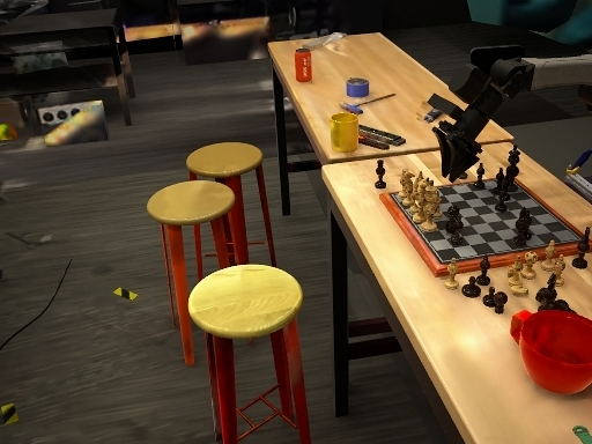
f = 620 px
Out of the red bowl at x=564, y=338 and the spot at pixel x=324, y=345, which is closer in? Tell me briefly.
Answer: The red bowl at x=564, y=338 is closer.
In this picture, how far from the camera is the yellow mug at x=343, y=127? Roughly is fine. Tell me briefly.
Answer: Its depth is about 6ft.
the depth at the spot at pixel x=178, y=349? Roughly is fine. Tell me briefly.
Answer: Maybe 9ft.
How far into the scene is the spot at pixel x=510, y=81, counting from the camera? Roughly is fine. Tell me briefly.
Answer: The spot at pixel x=510, y=81 sits about 4ft away.
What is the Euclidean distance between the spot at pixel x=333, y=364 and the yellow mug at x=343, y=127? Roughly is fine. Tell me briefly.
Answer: About 3ft, straight-line.
